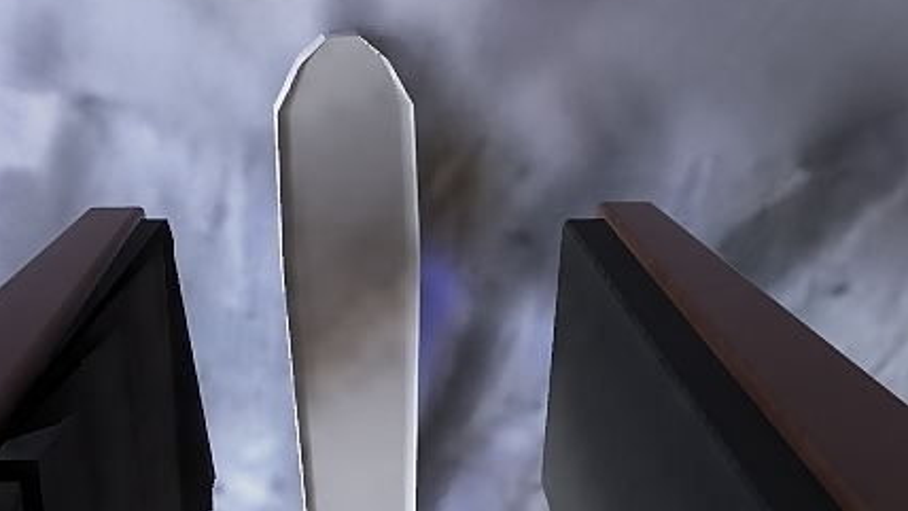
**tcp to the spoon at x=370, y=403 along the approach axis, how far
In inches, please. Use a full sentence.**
The spoon at x=370, y=403 lies ahead of the gripper tips, along the gripper axis, by 0.3 inches.

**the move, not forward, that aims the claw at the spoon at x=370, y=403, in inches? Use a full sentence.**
You point straight at the spoon at x=370, y=403 after moving 0.0 inches to the left and 0.4 inches down.

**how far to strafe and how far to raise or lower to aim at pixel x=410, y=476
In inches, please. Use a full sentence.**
The horizontal and vertical correction to target pixel x=410, y=476 is 0.2 inches to the right and 0.7 inches down.

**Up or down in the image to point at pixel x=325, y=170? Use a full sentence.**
Aiming the end effector at pixel x=325, y=170 requires, in the camera image, a move up.

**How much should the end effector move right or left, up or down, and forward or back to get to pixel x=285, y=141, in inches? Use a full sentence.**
The fingertips will meet pixel x=285, y=141 after a gripper-frame move of 0.3 inches to the left, 0.6 inches up and 0.4 inches forward.

